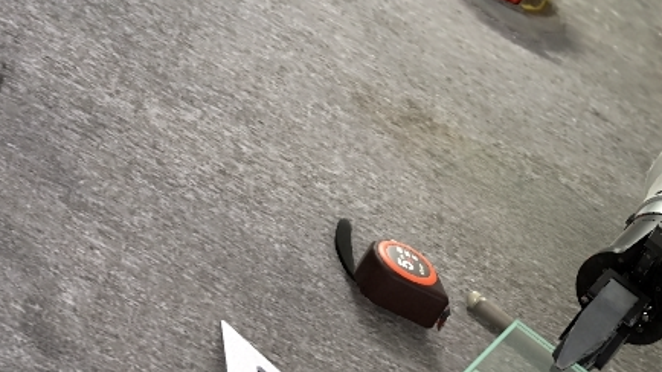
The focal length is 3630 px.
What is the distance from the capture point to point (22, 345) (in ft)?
7.82

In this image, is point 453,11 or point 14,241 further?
point 453,11

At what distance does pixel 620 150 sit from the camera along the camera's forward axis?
3237 millimetres

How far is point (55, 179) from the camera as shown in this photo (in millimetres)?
2607

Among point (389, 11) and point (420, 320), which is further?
point (389, 11)

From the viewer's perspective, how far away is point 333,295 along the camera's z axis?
8.831 ft

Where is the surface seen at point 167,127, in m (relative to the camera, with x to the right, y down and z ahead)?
(-0.125, -0.045, 2.777)

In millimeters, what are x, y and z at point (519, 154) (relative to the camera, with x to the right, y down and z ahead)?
(161, -27, 3105)

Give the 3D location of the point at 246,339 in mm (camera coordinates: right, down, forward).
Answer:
(-60, 108, 2560)

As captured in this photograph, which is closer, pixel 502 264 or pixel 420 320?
pixel 420 320

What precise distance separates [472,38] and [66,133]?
68.0cm

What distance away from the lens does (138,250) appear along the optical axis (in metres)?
2.58

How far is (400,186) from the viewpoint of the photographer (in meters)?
2.92

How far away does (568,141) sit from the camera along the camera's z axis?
3.19m

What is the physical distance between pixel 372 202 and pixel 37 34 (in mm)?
299

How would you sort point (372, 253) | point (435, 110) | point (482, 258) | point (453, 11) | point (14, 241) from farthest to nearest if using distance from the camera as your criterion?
1. point (453, 11)
2. point (435, 110)
3. point (482, 258)
4. point (372, 253)
5. point (14, 241)

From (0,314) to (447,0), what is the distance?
1.00 metres

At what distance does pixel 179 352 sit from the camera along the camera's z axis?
2491mm

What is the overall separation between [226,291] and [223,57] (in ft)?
1.26

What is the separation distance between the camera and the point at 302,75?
3.00 meters

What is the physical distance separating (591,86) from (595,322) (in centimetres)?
71.9

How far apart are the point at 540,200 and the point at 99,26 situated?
42.5 centimetres

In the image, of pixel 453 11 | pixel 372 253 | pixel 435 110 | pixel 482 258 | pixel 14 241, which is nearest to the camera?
pixel 14 241
